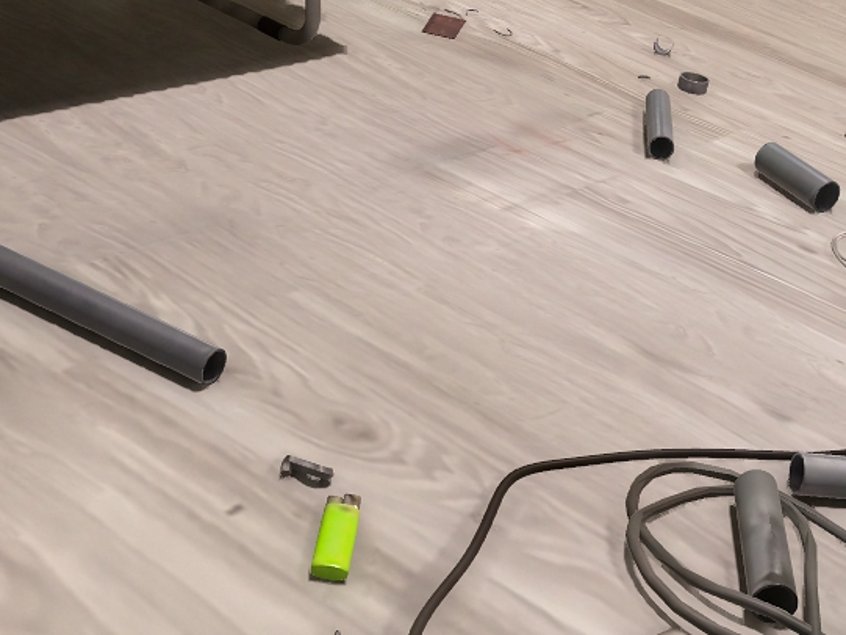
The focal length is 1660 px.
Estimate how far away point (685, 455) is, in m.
1.17
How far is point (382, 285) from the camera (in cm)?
131.5
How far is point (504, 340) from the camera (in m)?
1.28
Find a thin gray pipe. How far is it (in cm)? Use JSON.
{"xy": [33, 282], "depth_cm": 116.1}
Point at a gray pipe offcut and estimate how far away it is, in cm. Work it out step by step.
Location: (765, 551)
Endpoints: (741, 547), (786, 539)
Size in pixels = sqrt((786 - 741)**2 + (547 - 539)**2) = 46 px
Physical size ~ 2.9 cm
Depth = focal length * physical size / size in pixels = 1660 * 2.9 / 46 = 104.7 cm
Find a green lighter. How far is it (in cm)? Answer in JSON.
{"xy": [338, 527], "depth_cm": 99.9}
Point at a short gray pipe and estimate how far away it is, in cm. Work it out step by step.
Location: (806, 179)
Endpoints: (758, 151), (836, 203)
Size in pixels = sqrt((836 - 758)**2 + (203 - 151)**2) = 94 px
Physical size ~ 9.9 cm
Depth = focal length * physical size / size in pixels = 1660 * 9.9 / 94 = 174.8 cm
